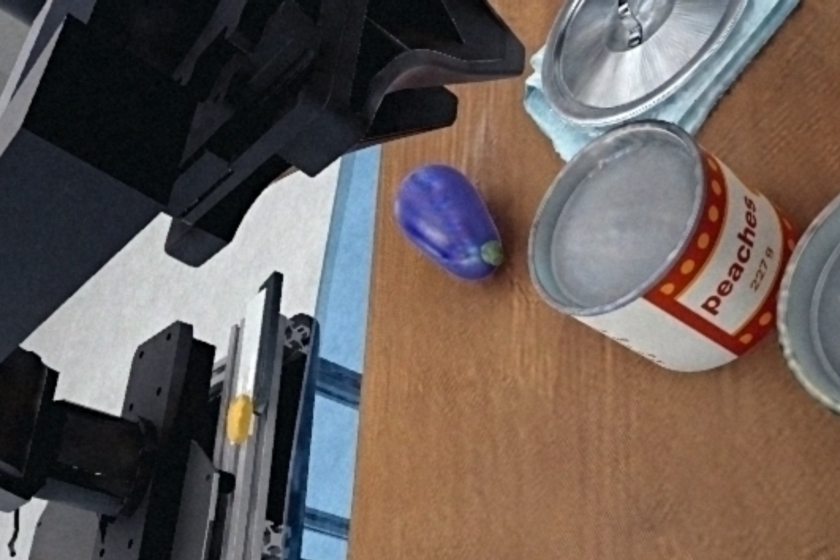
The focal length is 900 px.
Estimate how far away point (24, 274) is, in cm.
17.2
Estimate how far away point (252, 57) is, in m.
0.19
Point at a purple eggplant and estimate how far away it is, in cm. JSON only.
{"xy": [461, 239], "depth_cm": 39.4}
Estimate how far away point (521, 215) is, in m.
0.41
